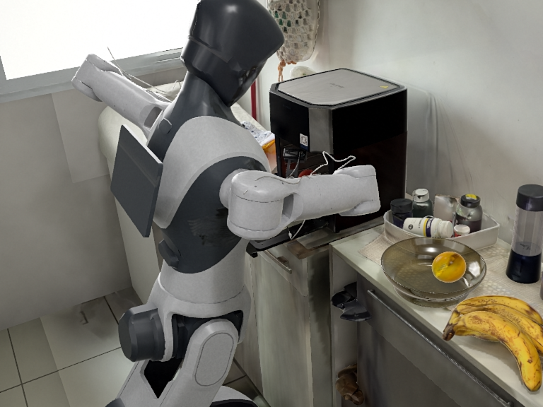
I want to know how far the cabinet door near (284,372) is from the camera.
(a) 3.88 m
(b) 6.98 m
(c) 2.15 m
(d) 12.58 m
-> c
I want to know how far the clear blender bottle near (522,268) is from the camera.
(a) 1.51 m
(b) 0.71 m
-> a
I want to know how far the surface at (484,333) is from the camera.
(a) 7.85 m
(b) 1.27 m
(c) 2.34 m
(d) 4.28 m
-> b
I want to know how far the orange fruit near (452,263) is from the camera.
(a) 1.50 m
(b) 2.50 m
-> a
